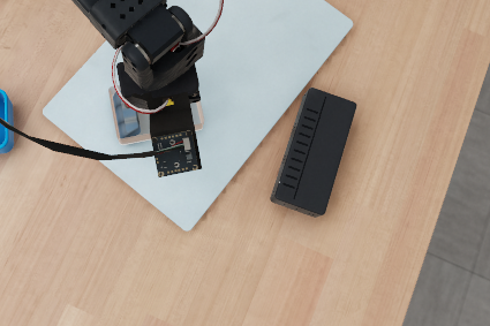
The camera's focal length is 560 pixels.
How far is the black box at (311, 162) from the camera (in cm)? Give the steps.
True span ≈ 12.4 cm
Edge pixels: (296, 210), (333, 94)
Apparent span = √((333 − 296)² + (210 − 94)²) = 122 px
Depth = focal length × true span / apparent span = 560 × 12.4 / 122 = 56.9 cm
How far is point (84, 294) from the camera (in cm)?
54.5
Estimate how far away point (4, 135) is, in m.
0.58
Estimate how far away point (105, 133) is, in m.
0.58
